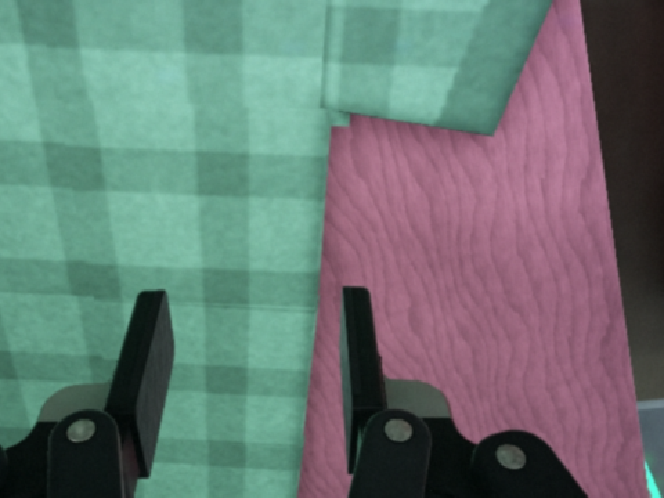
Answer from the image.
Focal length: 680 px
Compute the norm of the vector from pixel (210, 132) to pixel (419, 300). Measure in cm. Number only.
8.8
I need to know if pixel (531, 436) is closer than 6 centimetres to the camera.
No.
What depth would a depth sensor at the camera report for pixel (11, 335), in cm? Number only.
22.0
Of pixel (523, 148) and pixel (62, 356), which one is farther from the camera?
pixel (62, 356)
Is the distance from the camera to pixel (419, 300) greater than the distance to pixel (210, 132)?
Yes.
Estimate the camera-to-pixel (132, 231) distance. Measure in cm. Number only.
19.8
